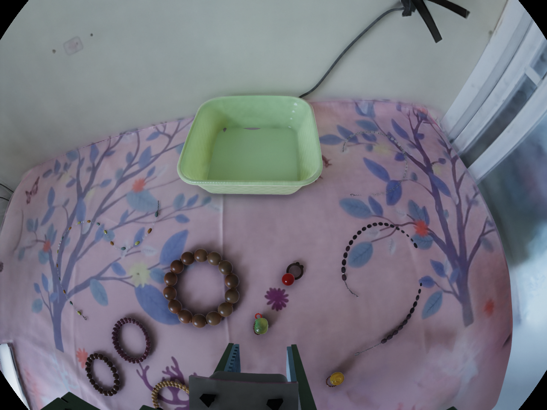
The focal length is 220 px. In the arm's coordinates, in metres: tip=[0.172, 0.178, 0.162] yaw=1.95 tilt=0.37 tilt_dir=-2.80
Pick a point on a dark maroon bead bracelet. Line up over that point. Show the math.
Dark maroon bead bracelet: pixel (142, 357)
Spot straight below the gripper: (265, 341)
Gap right in the picture ≈ -0.142 m
Gap up in the picture ≈ -0.038 m
Picture right, in the arm's axes = (cos(yaw), sin(yaw)) = (cos(1.95), sin(1.95)) = (-0.370, 0.929)
Picture up, in the arm's axes = (-sin(yaw), cos(yaw)) = (-0.929, -0.370)
Move = gap right × picture right + gap up × picture up = -0.142 × (-0.370, 0.929) + (-0.038) × (-0.929, -0.370) = (0.088, -0.118) m
Target = tip + move = (0.172, 0.178) + (0.088, -0.118) = (0.260, 0.060) m
Length of the move = √(0.088² + (-0.118)²) = 0.147 m
Already lined up (within 0.02 m)? 0.147 ≥ 0.02, so no
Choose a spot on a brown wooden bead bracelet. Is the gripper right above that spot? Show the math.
Brown wooden bead bracelet: pixel (185, 318)
Spot straight below the gripper: (265, 341)
Gap right in the picture ≈ -0.086 m
Gap up in the picture ≈ 0.020 m
Picture right, in the arm's axes = (cos(yaw), sin(yaw)) = (cos(1.95), sin(1.95)) = (-0.370, 0.929)
Picture up, in the arm's axes = (-sin(yaw), cos(yaw)) = (-0.929, -0.370)
Move = gap right × picture right + gap up × picture up = -0.086 × (-0.370, 0.929) + 0.020 × (-0.929, -0.370) = (0.013, -0.087) m
Target = tip + move = (0.172, 0.178) + (0.013, -0.087) = (0.185, 0.091) m
Length of the move = √(0.013² + (-0.087)²) = 0.088 m
Lined up (within 0.02 m)? 0.088 ≥ 0.02, so no
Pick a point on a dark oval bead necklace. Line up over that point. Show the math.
Dark oval bead necklace: pixel (395, 332)
Spot straight below the gripper: (265, 341)
Gap right in the picture ≈ 0.155 m
Gap up in the picture ≈ -0.007 m (measured parallel to the ground, though from here the point appears above the landing spot)
Picture right, in the arm's axes = (cos(yaw), sin(yaw)) = (cos(1.95), sin(1.95)) = (-0.370, 0.929)
Picture up, in the arm's axes = (-sin(yaw), cos(yaw)) = (-0.929, -0.370)
Move = gap right × picture right + gap up × picture up = 0.155 × (-0.370, 0.929) + (-0.007) × (-0.929, -0.370) = (-0.051, 0.147) m
Target = tip + move = (0.172, 0.178) + (-0.051, 0.147) = (0.121, 0.325) m
Length of the move = √((-0.051)² + 0.147²) = 0.156 m
Already lined up (within 0.02 m)? 0.156 ≥ 0.02, so no
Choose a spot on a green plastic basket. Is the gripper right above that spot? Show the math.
Green plastic basket: pixel (263, 168)
Spot straight below the gripper: (265, 341)
Gap right in the picture ≈ -0.005 m
Gap up in the picture ≈ 0.224 m
Picture right, in the arm's axes = (cos(yaw), sin(yaw)) = (cos(1.95), sin(1.95)) = (-0.370, 0.929)
Picture up, in the arm's axes = (-sin(yaw), cos(yaw)) = (-0.929, -0.370)
Move = gap right × picture right + gap up × picture up = -0.005 × (-0.370, 0.929) + 0.224 × (-0.929, -0.370) = (-0.206, -0.088) m
Target = tip + move = (0.172, 0.178) + (-0.206, -0.088) = (-0.034, 0.090) m
Length of the move = √((-0.206)² + (-0.088)²) = 0.224 m
Lined up (within 0.02 m)? 0.224 ≥ 0.02, so no
